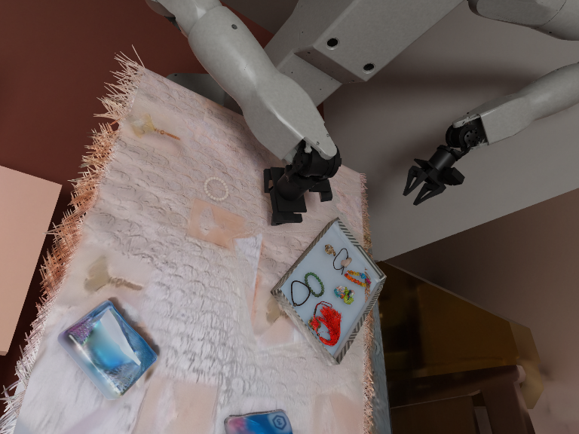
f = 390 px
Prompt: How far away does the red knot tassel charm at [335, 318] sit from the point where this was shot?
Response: Somewhere near 3.2 ft.

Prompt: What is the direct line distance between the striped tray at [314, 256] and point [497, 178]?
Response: Straight line: 3.2 ft.

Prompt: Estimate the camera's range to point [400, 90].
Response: About 7.3 ft.

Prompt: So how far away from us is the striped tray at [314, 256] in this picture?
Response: The striped tray at [314, 256] sits about 3.4 ft away.

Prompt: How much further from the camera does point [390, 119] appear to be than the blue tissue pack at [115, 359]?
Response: Roughly 5.3 ft farther from the camera.

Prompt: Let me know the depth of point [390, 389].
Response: Close to 4.6 ft.

